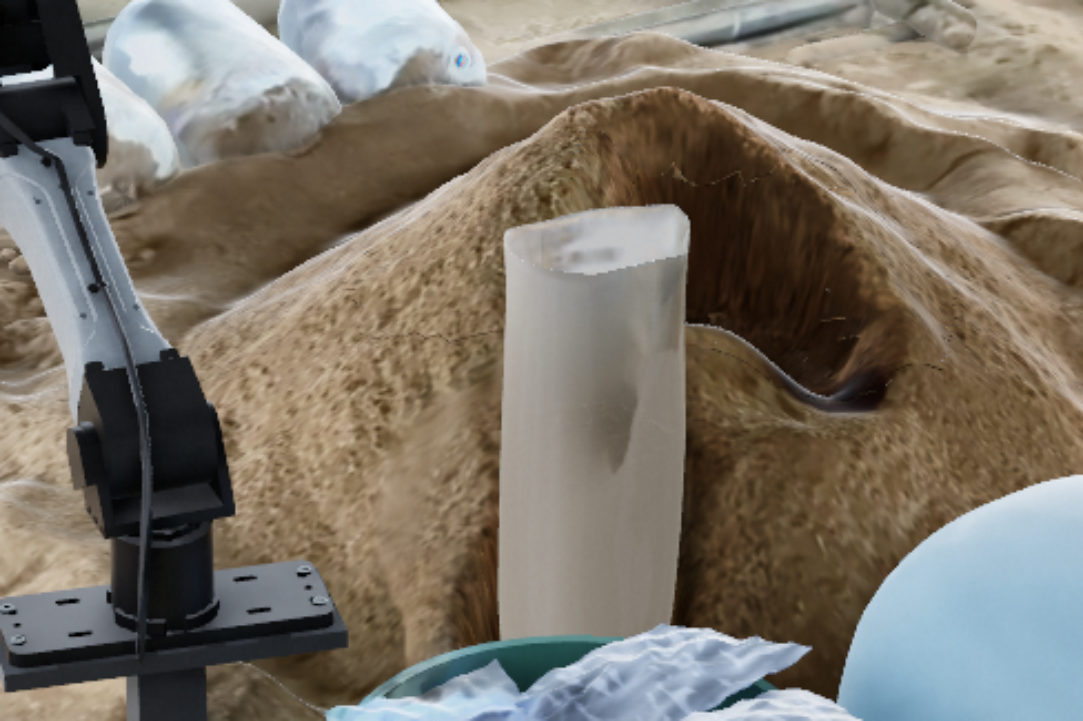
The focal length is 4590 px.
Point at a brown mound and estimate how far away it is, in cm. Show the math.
Pixel: (658, 127)
Opposite edges: (643, 91), (650, 176)
Span in pixels = √((650 - 643)² + (176 - 91)²) = 85 px
Actual span ≈ 6.0 cm
Depth = focal length · actual span / span in pixels = 4590 · 6.0 / 85 = 324.0 cm
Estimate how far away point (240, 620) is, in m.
2.763
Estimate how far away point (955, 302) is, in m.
3.182
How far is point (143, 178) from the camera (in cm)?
349.3
